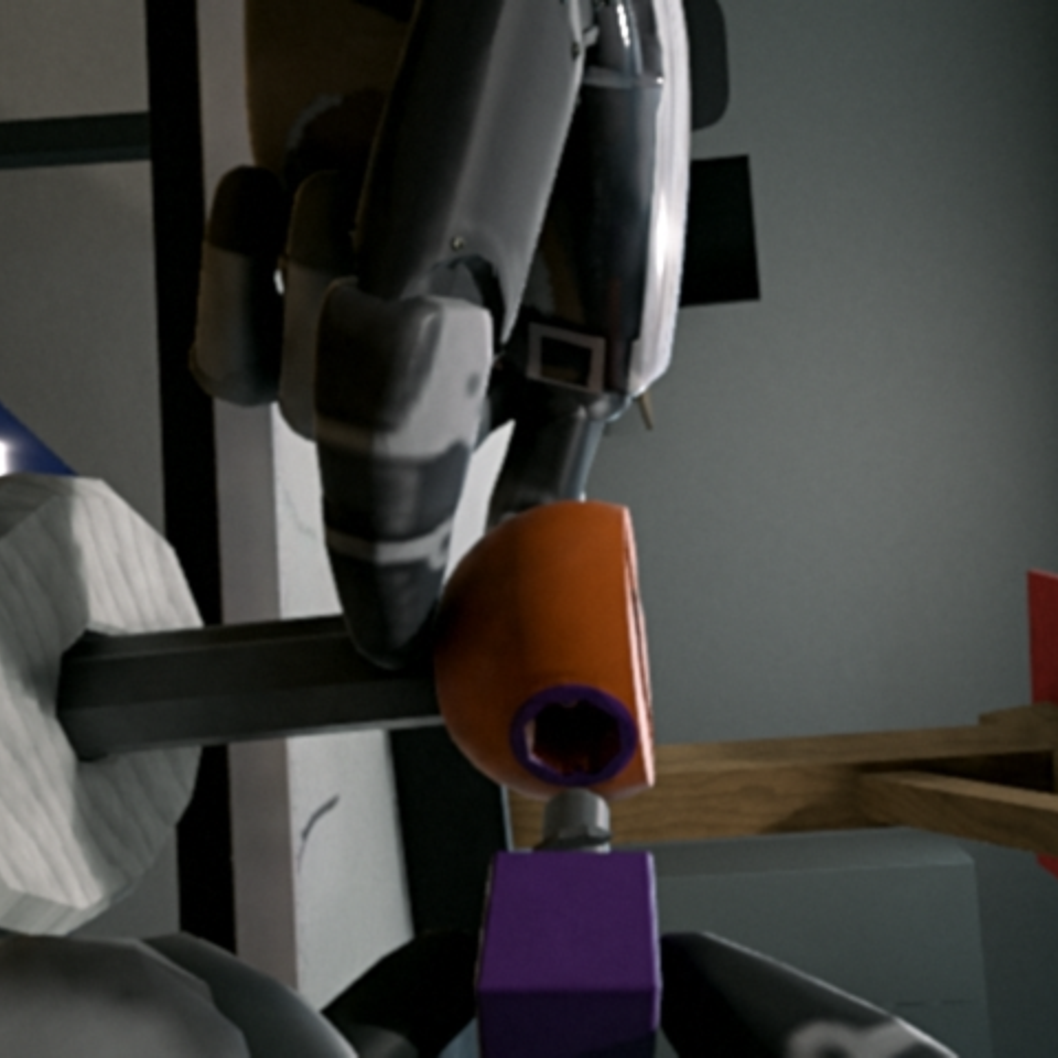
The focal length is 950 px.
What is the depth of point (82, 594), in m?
0.15
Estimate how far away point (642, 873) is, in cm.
9.7
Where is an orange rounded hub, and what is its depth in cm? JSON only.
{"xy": [503, 668], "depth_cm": 12.9}
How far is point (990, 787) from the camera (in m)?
0.32
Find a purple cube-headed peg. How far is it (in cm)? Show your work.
Pixel: (587, 959)
Edge pixels: (482, 923), (656, 923)
Apparent size = 656 − 482 = 174 px
Real size ≈ 1.7 cm
Distance from the camera = focal length × real size ÷ apparent size = 950 × 1.7 ÷ 174 = 9.3 cm
